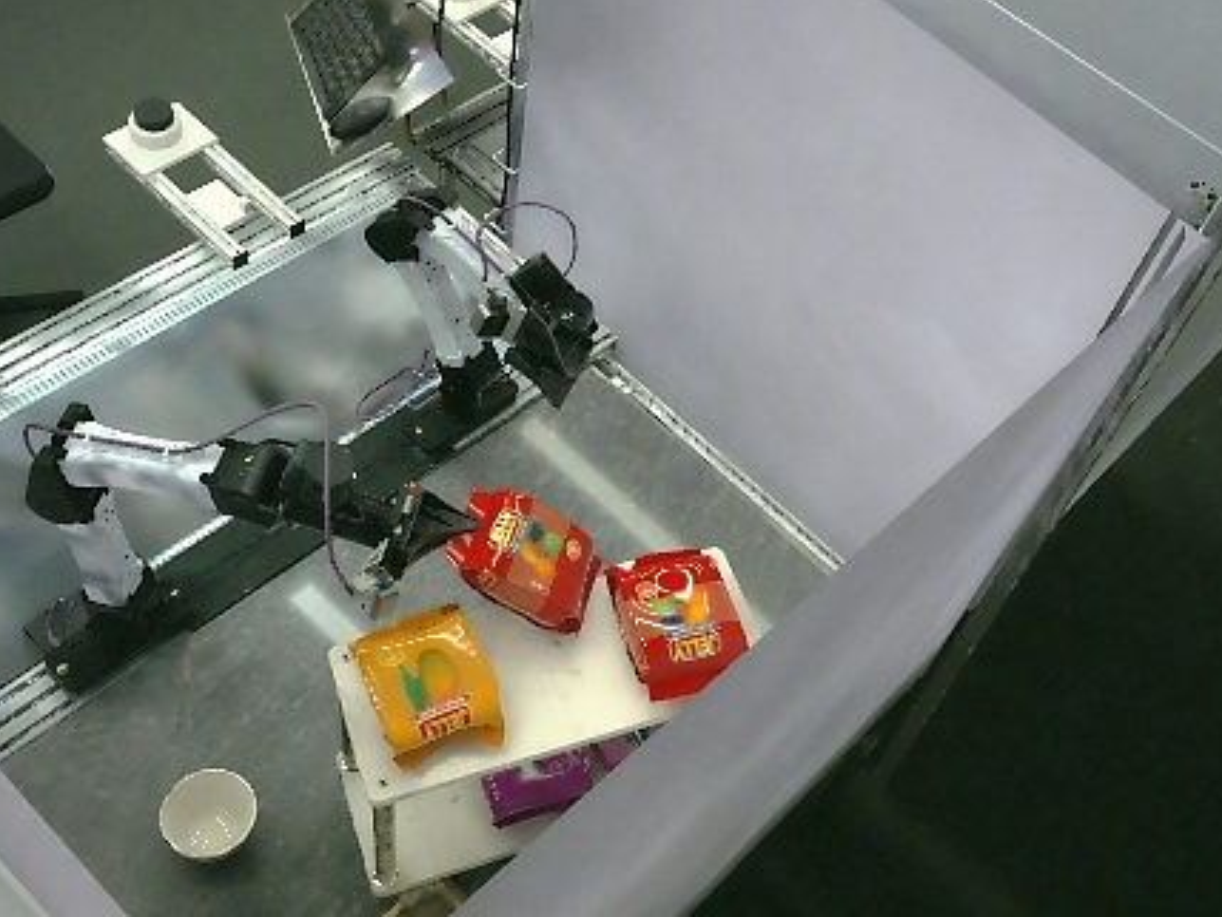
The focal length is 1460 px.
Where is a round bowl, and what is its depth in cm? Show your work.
Location: (189, 807)
Endpoints: (177, 783), (238, 845)
Size in pixels = √((238 − 177)² + (845 − 783)²) = 87 px
True size ≈ 11.2 cm
Depth = focal length × true size / size in pixels = 1460 × 11.2 / 87 = 188.0 cm
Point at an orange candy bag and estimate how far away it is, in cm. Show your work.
Location: (454, 682)
Endpoints: (406, 618), (453, 739)
Size in pixels = √((453 − 406)² + (739 − 618)²) = 130 px
True size ≈ 15.2 cm
Depth = focal length × true size / size in pixels = 1460 × 15.2 / 130 = 170.7 cm
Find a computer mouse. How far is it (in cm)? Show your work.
Location: (363, 112)
Endpoints: (330, 133), (395, 101)
Size in pixels = √((395 − 330)² + (133 − 101)²) = 72 px
True size ≈ 10.8 cm
Depth = focal length × true size / size in pixels = 1460 × 10.8 / 72 = 219.0 cm
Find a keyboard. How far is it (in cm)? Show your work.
Location: (357, 49)
Endpoints: (302, 57), (375, 30)
Size in pixels = √((375 − 302)² + (57 − 30)²) = 78 px
True size ≈ 12.3 cm
Depth = focal length × true size / size in pixels = 1460 × 12.3 / 78 = 230.2 cm
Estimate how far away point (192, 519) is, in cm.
215.5
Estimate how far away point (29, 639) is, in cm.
200.2
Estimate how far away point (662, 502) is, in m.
2.31
